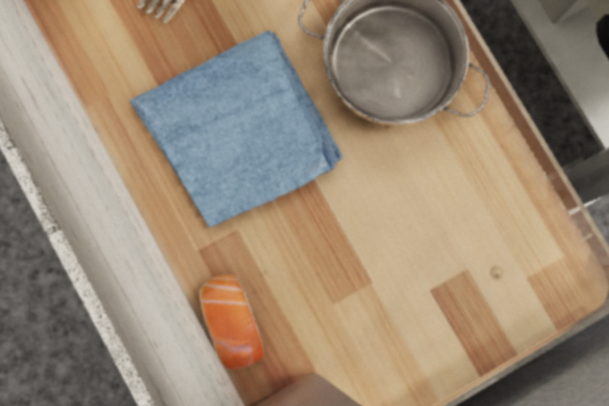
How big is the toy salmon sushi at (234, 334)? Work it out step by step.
Actual span ≈ 6.2 cm
Edge pixels: (215, 277), (245, 367)
Apparent span = √((245 - 215)² + (367 - 277)²) = 95 px
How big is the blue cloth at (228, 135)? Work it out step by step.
Actual span ≈ 10.5 cm
Edge pixels: (171, 167), (307, 92)
Apparent span = √((307 - 171)² + (167 - 92)²) = 155 px
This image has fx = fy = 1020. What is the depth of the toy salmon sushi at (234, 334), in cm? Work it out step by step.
Distance from the camera = focal length × actual span / apparent span = 1020 × 6.2 / 95 = 66.6 cm
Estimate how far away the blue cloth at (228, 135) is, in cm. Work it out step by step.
Distance from the camera = focal length × actual span / apparent span = 1020 × 10.5 / 155 = 69.1 cm
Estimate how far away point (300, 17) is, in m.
0.681
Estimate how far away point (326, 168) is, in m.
0.685
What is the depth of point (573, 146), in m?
1.260
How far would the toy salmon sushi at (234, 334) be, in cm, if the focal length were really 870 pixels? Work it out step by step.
Distance from the camera = focal length × actual span / apparent span = 870 × 6.2 / 95 = 56.8 cm
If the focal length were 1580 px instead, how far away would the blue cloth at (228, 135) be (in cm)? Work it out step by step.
Distance from the camera = focal length × actual span / apparent span = 1580 × 10.5 / 155 = 107.0 cm
